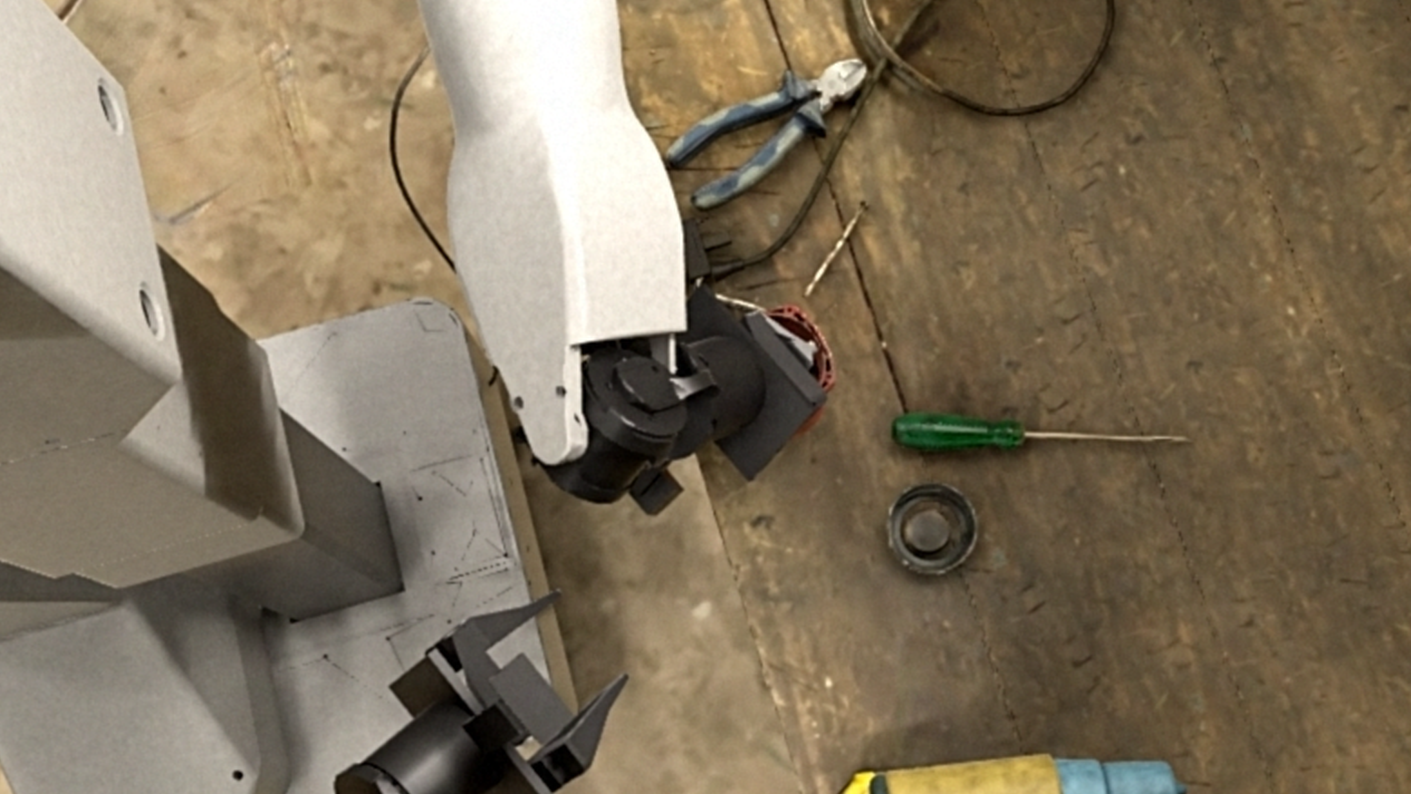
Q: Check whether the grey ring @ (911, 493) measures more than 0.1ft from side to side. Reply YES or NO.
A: YES
